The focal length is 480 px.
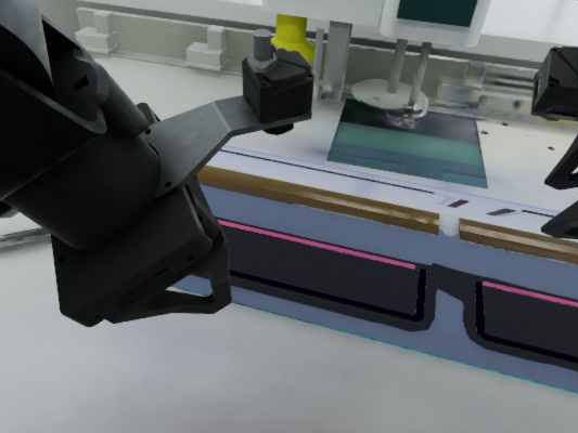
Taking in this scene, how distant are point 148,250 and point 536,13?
1.356m

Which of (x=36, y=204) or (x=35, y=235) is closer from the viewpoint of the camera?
(x=36, y=204)

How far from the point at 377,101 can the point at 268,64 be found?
52.7cm

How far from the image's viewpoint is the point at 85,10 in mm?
805

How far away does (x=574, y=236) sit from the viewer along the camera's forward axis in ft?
1.061

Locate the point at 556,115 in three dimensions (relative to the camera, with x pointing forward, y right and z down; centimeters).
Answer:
(23.8, 13.1, -5.0)

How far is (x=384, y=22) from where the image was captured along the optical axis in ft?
1.962

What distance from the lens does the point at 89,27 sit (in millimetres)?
818

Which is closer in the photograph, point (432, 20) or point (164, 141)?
point (164, 141)

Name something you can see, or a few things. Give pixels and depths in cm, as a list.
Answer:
- blue tray (321,248): 46.2 cm

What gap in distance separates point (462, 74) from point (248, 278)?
507 mm

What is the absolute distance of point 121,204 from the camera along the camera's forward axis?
189 mm

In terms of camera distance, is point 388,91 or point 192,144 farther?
point 388,91

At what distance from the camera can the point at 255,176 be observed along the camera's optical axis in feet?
1.810

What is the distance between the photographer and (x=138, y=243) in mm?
193

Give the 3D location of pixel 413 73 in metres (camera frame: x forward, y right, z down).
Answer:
(0.747, 0.193, -0.223)

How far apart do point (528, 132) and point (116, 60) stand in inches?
26.23

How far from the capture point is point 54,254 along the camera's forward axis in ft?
0.680
